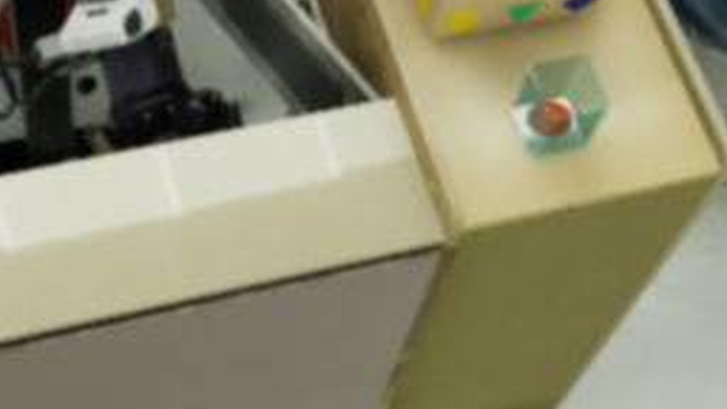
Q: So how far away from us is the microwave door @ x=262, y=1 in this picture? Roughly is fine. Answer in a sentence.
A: From where the picture was taken, the microwave door @ x=262, y=1 is about 1.5 meters away.
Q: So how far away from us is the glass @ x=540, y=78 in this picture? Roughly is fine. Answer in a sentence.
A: From where the picture was taken, the glass @ x=540, y=78 is about 1.4 meters away.
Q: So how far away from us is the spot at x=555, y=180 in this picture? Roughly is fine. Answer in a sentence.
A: From where the picture was taken, the spot at x=555, y=180 is about 1.4 meters away.
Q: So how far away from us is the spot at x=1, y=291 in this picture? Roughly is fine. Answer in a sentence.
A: From where the picture was taken, the spot at x=1, y=291 is about 1.3 meters away.
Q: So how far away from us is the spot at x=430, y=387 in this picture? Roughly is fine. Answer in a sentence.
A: From where the picture was taken, the spot at x=430, y=387 is about 1.7 meters away.
